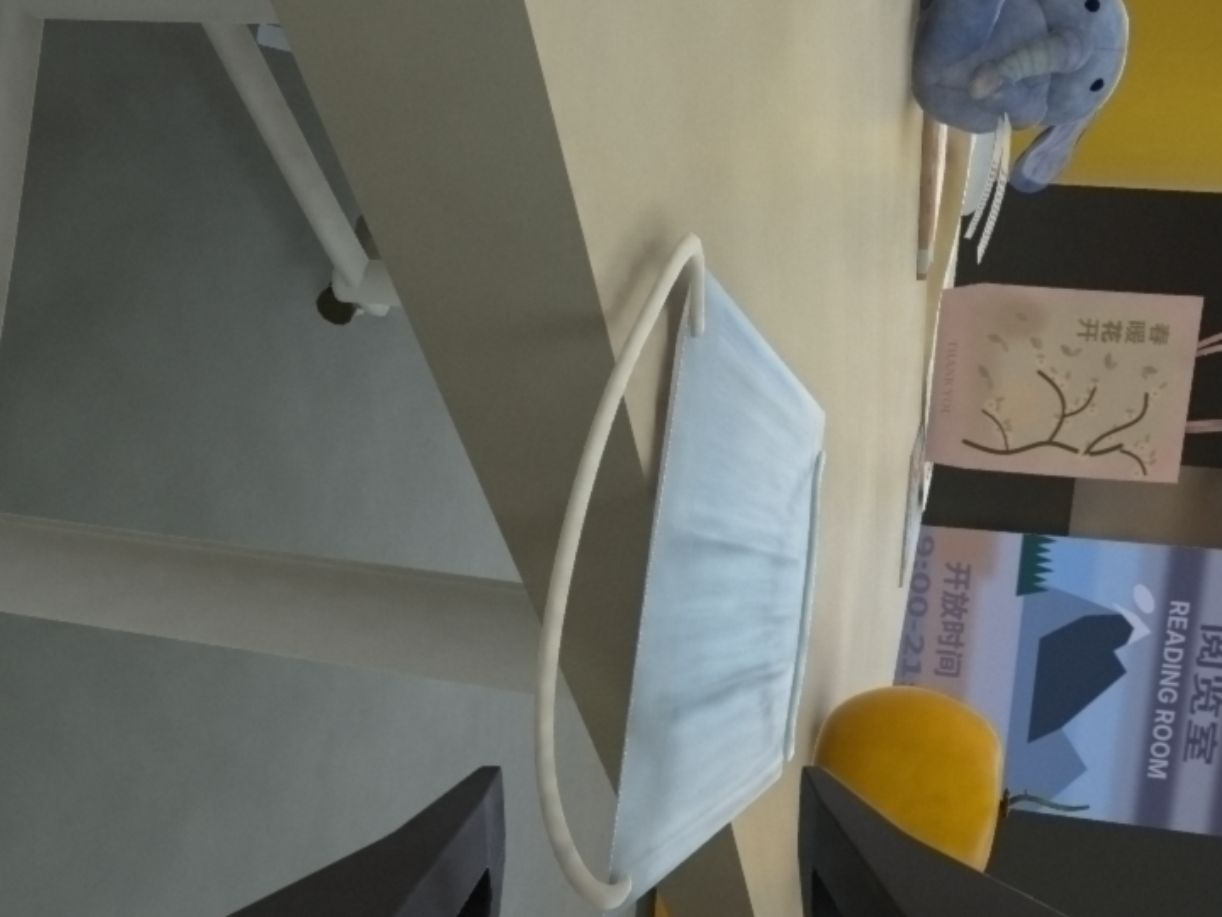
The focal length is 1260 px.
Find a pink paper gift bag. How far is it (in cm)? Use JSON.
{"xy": [1003, 374], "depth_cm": 99.1}
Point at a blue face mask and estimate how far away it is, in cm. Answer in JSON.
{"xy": [745, 634], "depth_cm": 24.5}
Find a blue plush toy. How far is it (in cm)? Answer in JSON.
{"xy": [1010, 70], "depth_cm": 50.6}
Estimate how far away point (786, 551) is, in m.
0.294
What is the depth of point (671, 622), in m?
0.180
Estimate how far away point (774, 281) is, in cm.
25.2
